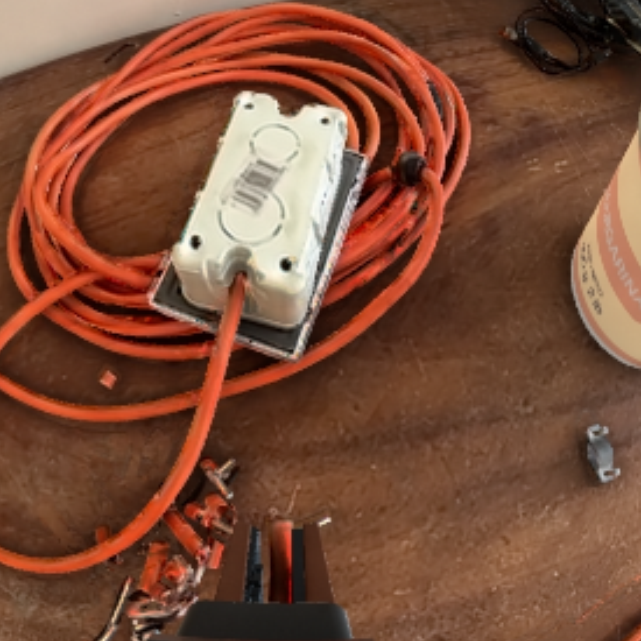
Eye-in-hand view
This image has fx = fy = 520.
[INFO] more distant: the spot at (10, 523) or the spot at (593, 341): spot at (593, 341)
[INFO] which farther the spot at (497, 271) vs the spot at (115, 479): spot at (497, 271)
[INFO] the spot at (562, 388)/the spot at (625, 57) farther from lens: spot at (625, 57)
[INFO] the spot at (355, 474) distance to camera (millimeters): 245
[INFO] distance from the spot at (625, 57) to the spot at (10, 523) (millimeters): 554
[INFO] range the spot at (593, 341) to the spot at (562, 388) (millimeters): 35
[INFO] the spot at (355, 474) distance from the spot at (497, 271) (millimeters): 136
